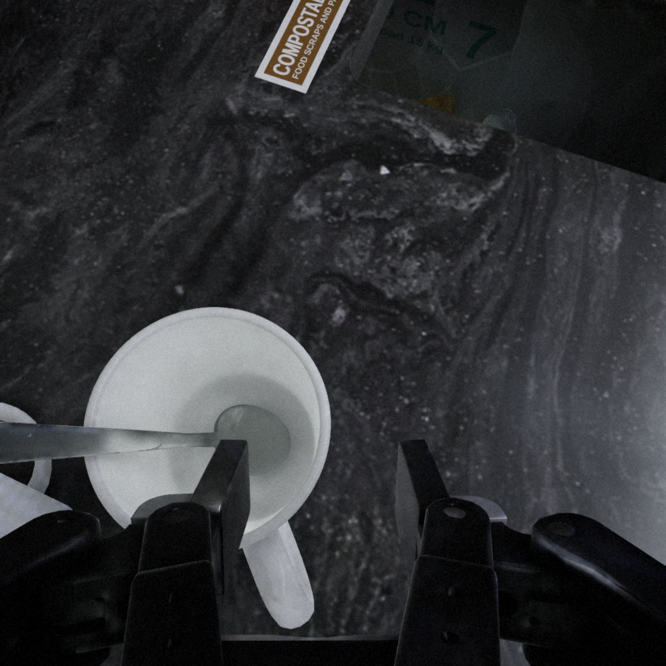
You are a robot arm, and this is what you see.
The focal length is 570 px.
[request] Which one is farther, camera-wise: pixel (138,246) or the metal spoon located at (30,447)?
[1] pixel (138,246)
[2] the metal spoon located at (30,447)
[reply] 1
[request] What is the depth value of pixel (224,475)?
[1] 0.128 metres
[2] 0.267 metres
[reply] 1
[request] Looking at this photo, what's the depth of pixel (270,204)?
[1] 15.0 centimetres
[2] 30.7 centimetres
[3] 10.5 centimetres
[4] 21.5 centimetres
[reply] 2
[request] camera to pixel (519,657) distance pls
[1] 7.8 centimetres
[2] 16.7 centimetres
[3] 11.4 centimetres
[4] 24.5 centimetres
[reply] 4
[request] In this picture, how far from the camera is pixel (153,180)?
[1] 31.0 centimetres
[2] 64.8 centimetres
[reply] 1
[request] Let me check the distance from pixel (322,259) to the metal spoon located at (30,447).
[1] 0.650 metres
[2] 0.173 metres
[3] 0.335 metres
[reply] 2
